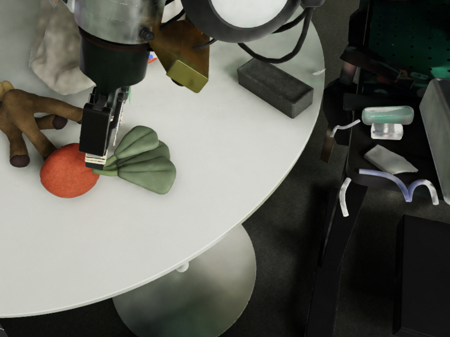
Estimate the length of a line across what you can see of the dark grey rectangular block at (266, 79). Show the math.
Actual span ≈ 13.0 cm
Endpoints: (243, 65), (308, 107)
Span in the image = √((308 - 243)² + (107 - 65)²) = 77 px
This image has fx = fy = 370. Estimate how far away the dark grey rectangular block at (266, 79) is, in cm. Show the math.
Depth = focal length × actual span / span in the image = 370 × 13.0 / 77 = 62.5 cm
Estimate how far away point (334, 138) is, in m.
0.685
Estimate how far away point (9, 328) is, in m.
1.500
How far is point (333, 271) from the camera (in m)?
1.351
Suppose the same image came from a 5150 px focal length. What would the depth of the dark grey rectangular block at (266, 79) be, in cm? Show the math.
Depth = focal length × actual span / span in the image = 5150 × 13.0 / 77 = 869.5 cm
